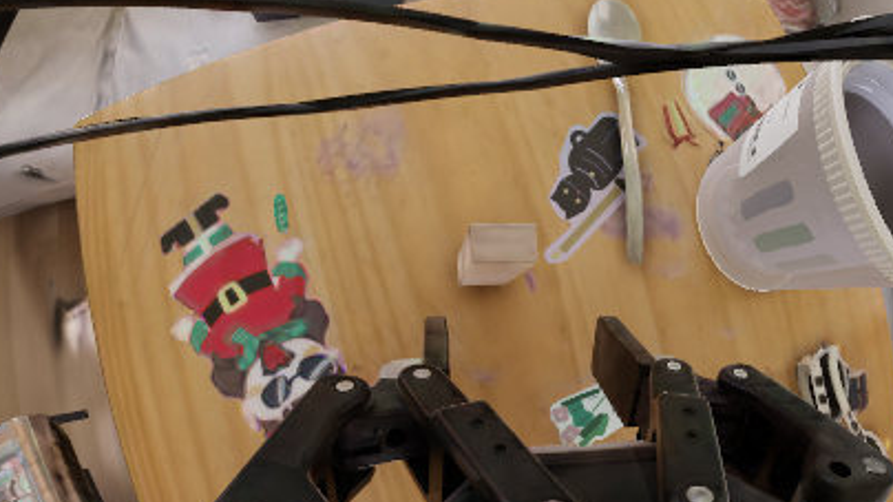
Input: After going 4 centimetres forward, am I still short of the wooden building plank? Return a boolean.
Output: false
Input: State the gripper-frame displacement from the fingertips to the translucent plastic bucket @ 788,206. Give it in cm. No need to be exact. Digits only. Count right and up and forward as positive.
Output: [+12, +5, +1]
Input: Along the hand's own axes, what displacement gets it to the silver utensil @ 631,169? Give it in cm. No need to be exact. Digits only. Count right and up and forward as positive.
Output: [+8, +5, +10]
